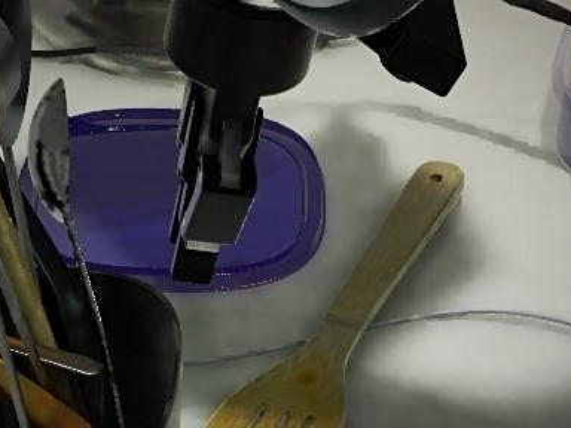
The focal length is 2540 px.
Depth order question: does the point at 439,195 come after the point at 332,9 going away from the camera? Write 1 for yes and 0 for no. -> 1
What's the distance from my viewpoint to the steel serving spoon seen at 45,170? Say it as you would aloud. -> One hundred twelve centimetres
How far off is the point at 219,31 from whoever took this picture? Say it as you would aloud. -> One hundred twenty-two centimetres
